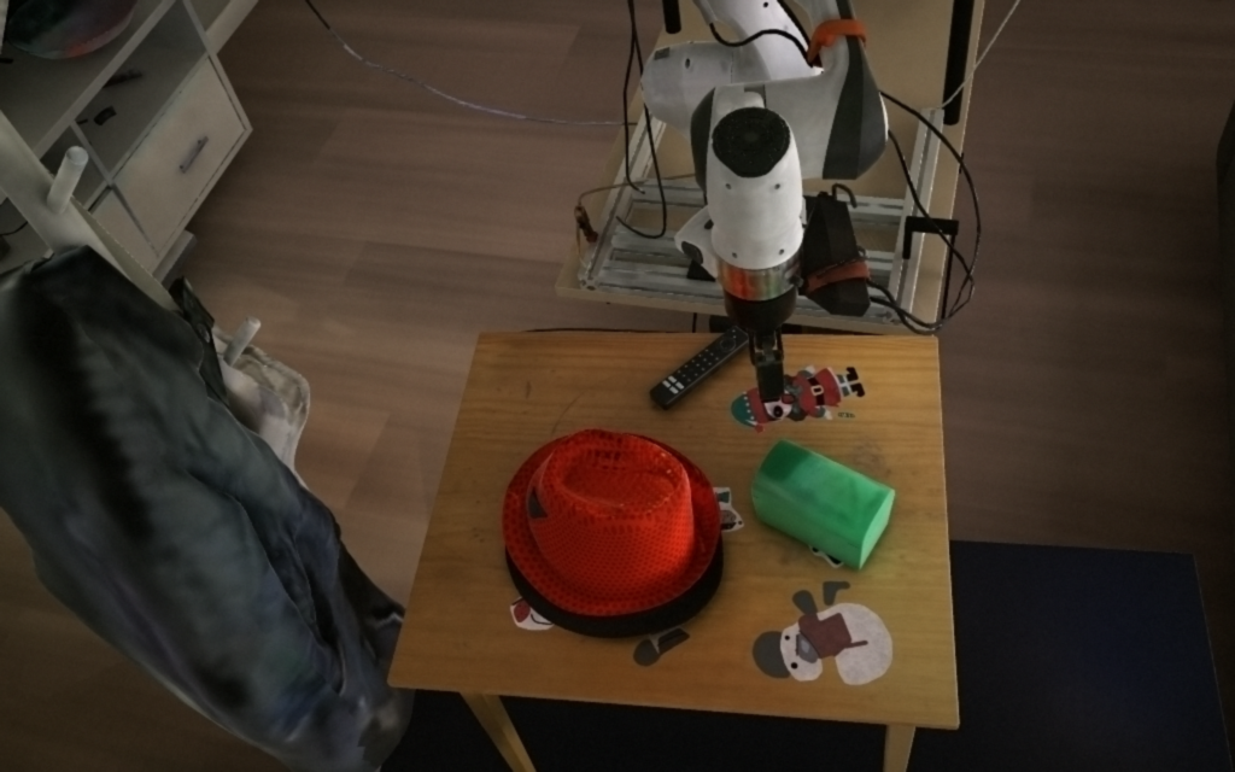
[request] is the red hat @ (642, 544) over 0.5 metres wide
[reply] no
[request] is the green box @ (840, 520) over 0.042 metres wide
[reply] yes
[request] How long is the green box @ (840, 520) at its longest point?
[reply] roughly 0.148 metres
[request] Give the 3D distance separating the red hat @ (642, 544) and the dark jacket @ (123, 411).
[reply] roughly 0.507 metres
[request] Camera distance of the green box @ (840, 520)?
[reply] roughly 1.157 metres
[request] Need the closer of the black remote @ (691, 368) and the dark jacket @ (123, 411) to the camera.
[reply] the dark jacket
